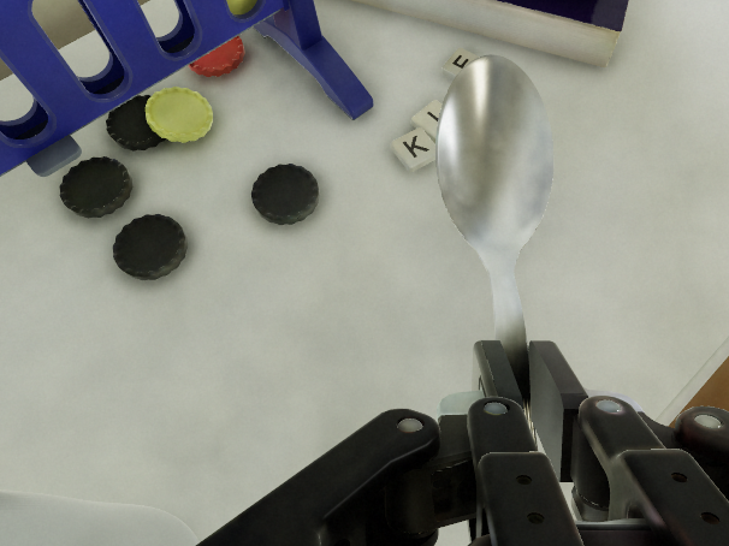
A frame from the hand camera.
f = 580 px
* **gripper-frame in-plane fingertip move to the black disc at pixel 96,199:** 7.0 inches to the left, then 1.3 inches up
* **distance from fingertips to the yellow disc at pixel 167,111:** 9.1 inches
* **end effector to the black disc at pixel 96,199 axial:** 5.2 inches
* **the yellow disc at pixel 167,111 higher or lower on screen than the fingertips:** higher
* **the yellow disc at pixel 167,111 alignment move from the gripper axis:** 5.9 inches to the left, then 2.9 inches up
